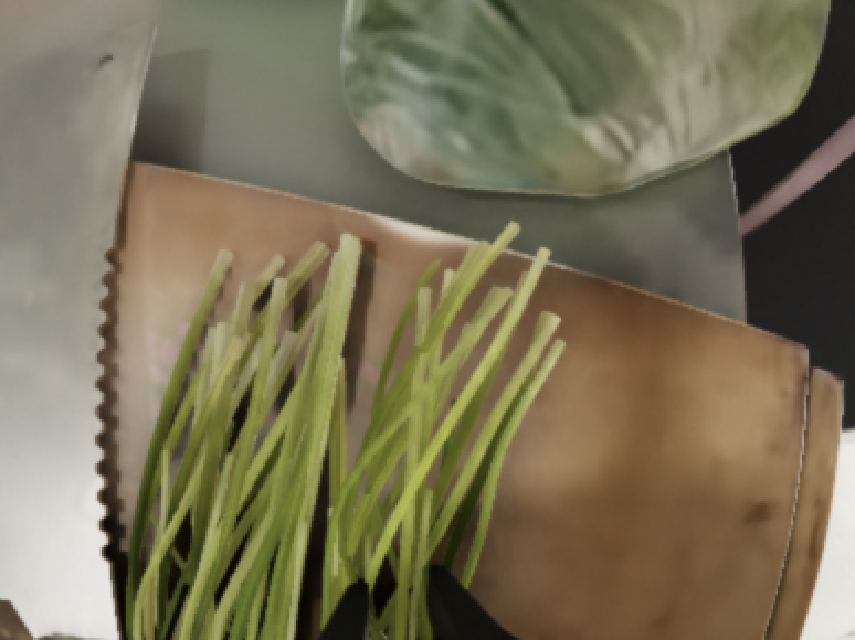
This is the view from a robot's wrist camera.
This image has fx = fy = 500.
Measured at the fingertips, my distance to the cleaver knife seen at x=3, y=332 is 12.4 centimeters.
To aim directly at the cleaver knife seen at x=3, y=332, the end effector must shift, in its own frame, up.
